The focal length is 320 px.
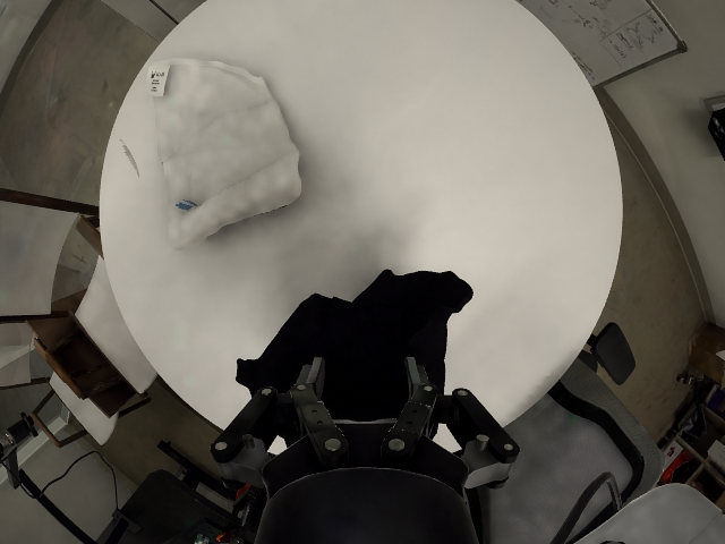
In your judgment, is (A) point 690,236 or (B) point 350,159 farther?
(A) point 690,236

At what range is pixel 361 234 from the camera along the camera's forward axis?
420 mm

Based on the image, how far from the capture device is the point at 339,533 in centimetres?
5.8

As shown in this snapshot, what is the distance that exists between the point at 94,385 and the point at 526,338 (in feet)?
3.727

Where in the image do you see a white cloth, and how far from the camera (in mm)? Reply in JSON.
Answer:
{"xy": [227, 110], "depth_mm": 336}

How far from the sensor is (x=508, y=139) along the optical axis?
0.390m

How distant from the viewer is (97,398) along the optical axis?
68.9 cm

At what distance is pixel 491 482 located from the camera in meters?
0.114

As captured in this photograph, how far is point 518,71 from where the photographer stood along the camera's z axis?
0.366 meters

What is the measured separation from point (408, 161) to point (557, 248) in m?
0.264

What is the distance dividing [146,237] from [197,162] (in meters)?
0.175

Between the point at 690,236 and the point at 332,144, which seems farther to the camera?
the point at 690,236

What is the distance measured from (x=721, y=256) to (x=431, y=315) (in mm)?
1844

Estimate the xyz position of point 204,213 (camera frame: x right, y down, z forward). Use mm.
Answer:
(-190, -70, 346)

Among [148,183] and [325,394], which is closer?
[325,394]

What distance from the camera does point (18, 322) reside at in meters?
0.619

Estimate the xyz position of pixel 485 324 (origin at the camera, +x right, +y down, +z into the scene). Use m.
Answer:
(0.184, 0.079, 0.449)

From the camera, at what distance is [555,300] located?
442mm
